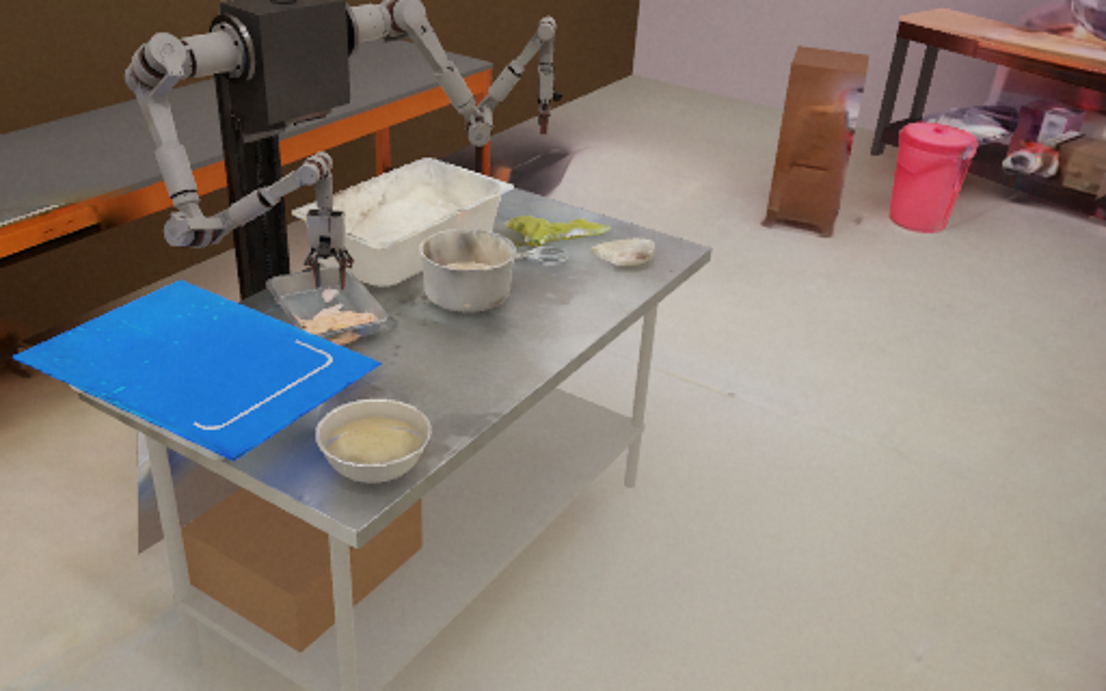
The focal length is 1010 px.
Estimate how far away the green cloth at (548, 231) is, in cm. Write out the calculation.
Actual size ~ 27.3 cm
Edge pixels: (514, 231), (608, 231)
Size in pixels = 608 - 514 = 94 px
Distance from the camera = focal length * actual size / size in pixels = 1010 * 27.3 / 94 = 293.3 cm
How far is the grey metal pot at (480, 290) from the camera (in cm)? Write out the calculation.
Actual size ~ 21.6 cm
Edge pixels: (423, 269), (511, 269)
Size in pixels = 511 - 423 = 88 px
Distance from the camera = focal length * actual size / size in pixels = 1010 * 21.6 / 88 = 247.9 cm
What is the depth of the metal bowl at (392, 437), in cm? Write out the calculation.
Actual size ~ 21.2 cm
Edge pixels: (315, 441), (427, 441)
Size in pixels = 427 - 315 = 112 px
Distance from the camera = focal length * actual size / size in pixels = 1010 * 21.2 / 112 = 191.2 cm
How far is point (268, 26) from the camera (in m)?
2.47
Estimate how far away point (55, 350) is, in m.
2.06
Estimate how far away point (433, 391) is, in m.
2.19
